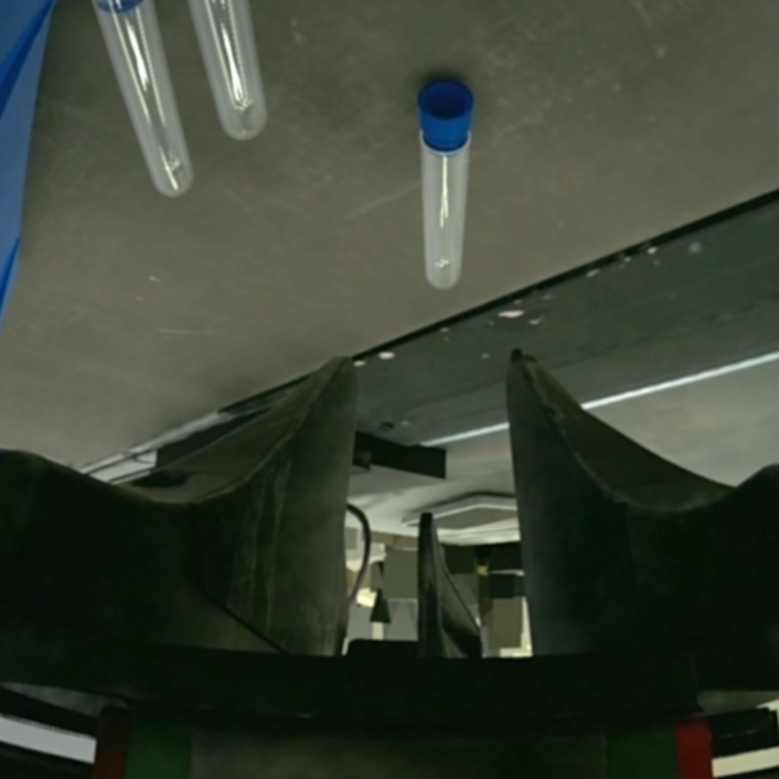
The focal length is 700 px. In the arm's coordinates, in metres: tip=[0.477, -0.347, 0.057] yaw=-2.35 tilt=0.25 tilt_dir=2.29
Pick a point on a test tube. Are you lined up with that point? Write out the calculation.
Test tube: at (440, 233)
Going straight down, the gripper lands at: (433, 165)
Offset right in the picture ≈ 0.001 m
Offset up in the picture ≈ -0.031 m
Picture right, in the arm's axes = (cos(yaw), sin(yaw)) = (cos(-2.35), sin(-2.35)) = (-0.703, -0.711)
Picture up, in the arm's axes = (-sin(yaw), cos(yaw)) = (0.711, -0.703)
Move = offset right × picture right + offset up × picture up = 0.001 × (-0.703, -0.711) + (-0.031) × (0.711, -0.703) = (-0.023, 0.021) m
New position = tip + move = (0.477, -0.347) + (-0.023, 0.021) = (0.454, -0.326) m
Length of the move = √((-0.023)² + 0.021²) = 0.031 m
Lined up (within 0.02 m)? 0.031 ≥ 0.02, so no
